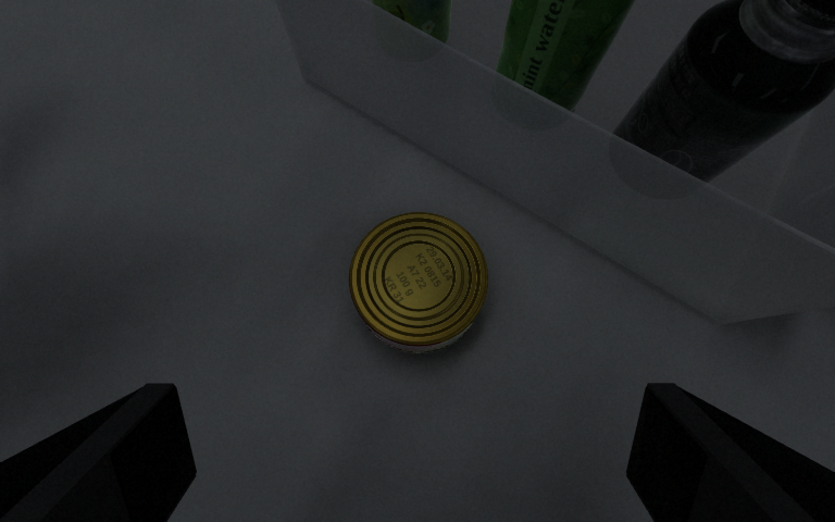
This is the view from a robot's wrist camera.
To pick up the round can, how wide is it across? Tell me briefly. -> I'd say 0.074 m.
